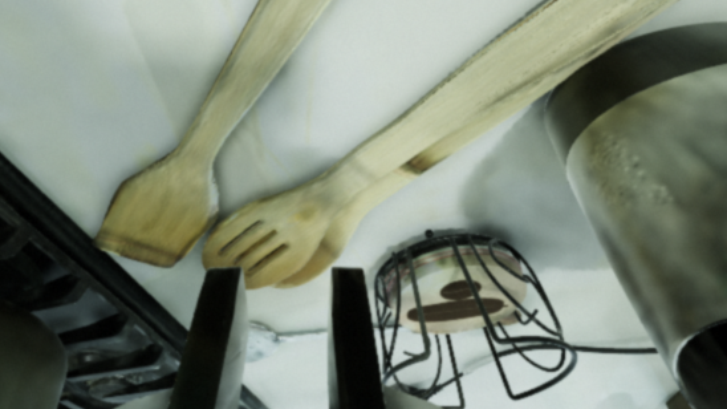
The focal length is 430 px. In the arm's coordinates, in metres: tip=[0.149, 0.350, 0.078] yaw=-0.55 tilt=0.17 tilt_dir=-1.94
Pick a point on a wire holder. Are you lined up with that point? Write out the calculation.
Wire holder: pixel (514, 340)
Where the gripper would land: (286, 26)
Gap right in the picture ≈ 0.122 m
Gap up in the picture ≈ -0.149 m
Picture right, in the arm's axes = (cos(yaw), sin(yaw)) = (cos(-0.55), sin(-0.55)) = (0.853, -0.523)
Picture up, in the arm's axes = (-sin(yaw), cos(yaw)) = (0.523, 0.853)
Move = gap right * picture right + gap up * picture up = 0.122 * (0.853, -0.523) + (-0.149) * (0.523, 0.853) = (0.026, -0.191) m
Goal = tip + move = (0.149, 0.350) + (0.026, -0.191) = (0.175, 0.159) m
Distance to move = sqrt(0.026^2 + (-0.191)^2) = 0.193 m
Lined up (within 0.02 m)? 0.193 >= 0.02, so no
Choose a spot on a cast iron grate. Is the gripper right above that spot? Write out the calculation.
Cast iron grate: pixel (8, 241)
Where the gripper would land: (286, 26)
Gap right in the picture ≈ -0.171 m
Gap up in the picture ≈ -0.123 m
Picture right, in the arm's axes = (cos(yaw), sin(yaw)) = (cos(-0.55), sin(-0.55)) = (0.853, -0.523)
Picture up, in the arm's axes = (-sin(yaw), cos(yaw)) = (0.523, 0.853)
Move = gap right * picture right + gap up * picture up = -0.171 * (0.853, -0.523) + (-0.123) * (0.523, 0.853) = (-0.210, -0.015) m
Goal = tip + move = (0.149, 0.350) + (-0.210, -0.015) = (-0.061, 0.335) m
Distance to move = sqrt((-0.210)^2 + (-0.015)^2) = 0.211 m
Lined up (within 0.02 m)? 0.211 >= 0.02, so no
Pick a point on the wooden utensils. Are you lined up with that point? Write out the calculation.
Wooden utensils: pixel (571, 37)
Where the gripper would land: (286, 26)
Gap right in the picture ≈ 0.127 m
Gap up in the picture ≈ -0.004 m
Picture right, in the arm's axes = (cos(yaw), sin(yaw)) = (cos(-0.55), sin(-0.55)) = (0.853, -0.523)
Picture up, in the arm's axes = (-sin(yaw), cos(yaw)) = (0.523, 0.853)
Move = gap right * picture right + gap up * picture up = 0.127 * (0.853, -0.523) + (-0.004) * (0.523, 0.853) = (0.106, -0.070) m
Goal = tip + move = (0.149, 0.350) + (0.106, -0.070) = (0.255, 0.280) m
Distance to move = sqrt(0.106^2 + (-0.070)^2) = 0.127 m
Lined up (within 0.02 m)? 0.127 >= 0.02, so no
